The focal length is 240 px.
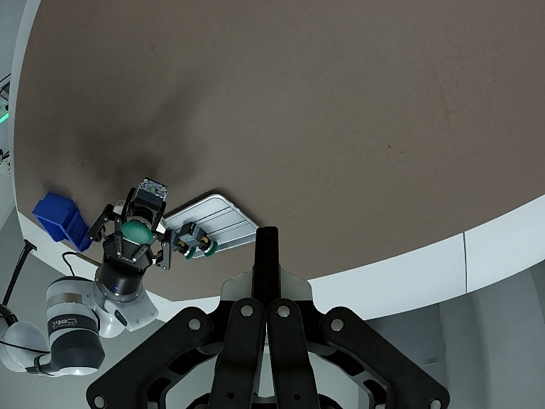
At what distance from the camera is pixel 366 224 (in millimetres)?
429

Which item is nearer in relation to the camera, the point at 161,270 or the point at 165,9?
the point at 165,9

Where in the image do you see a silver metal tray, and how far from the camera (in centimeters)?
(235, 223), 45.6 centimeters

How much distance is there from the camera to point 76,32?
0.18m

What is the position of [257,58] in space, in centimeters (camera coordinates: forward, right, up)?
(22.6, -1.6, 15.4)

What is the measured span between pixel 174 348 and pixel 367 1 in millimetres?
289

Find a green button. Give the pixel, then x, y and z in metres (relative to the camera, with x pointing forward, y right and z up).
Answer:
(142, 221), at (0.253, -0.149, -0.019)

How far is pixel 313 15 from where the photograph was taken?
0.18m

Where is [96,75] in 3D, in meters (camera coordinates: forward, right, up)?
(0.233, -0.233, 0.171)

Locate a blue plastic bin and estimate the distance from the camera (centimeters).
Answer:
(57, 220), 41.3 centimeters

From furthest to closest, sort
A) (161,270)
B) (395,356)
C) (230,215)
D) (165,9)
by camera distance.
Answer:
(161,270)
(230,215)
(165,9)
(395,356)

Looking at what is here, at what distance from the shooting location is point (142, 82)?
0.25 meters

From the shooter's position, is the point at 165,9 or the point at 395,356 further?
the point at 165,9

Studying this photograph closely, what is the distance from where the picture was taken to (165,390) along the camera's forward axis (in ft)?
0.23

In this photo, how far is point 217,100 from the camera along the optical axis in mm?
268

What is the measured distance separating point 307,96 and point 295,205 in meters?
0.19

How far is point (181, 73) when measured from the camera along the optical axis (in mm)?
241

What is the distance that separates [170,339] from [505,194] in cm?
56.2

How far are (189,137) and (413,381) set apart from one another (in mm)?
338

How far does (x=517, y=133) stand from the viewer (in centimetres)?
22.8
